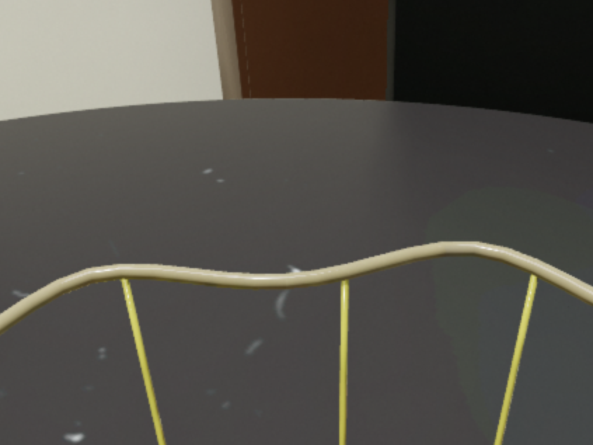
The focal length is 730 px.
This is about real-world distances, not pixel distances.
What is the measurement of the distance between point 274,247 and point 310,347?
0.086 meters

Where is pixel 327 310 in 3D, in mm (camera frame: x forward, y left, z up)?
(352, -15, -44)

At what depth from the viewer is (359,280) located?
1.222ft

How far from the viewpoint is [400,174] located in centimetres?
46.6

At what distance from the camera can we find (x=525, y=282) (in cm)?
36.3

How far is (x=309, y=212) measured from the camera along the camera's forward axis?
432 millimetres

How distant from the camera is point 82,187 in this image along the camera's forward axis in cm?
47.3

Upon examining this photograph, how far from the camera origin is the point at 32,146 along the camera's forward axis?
0.527 metres

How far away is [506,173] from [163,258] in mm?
218

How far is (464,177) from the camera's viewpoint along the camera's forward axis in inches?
18.05

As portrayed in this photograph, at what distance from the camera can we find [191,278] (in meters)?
0.167

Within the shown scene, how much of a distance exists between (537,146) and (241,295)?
24.0cm

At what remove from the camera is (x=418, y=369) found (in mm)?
313

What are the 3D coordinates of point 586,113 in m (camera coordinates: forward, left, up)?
(0.656, -0.258, 0.095)

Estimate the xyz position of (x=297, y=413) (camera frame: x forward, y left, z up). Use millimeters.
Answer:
(295, -1, -79)
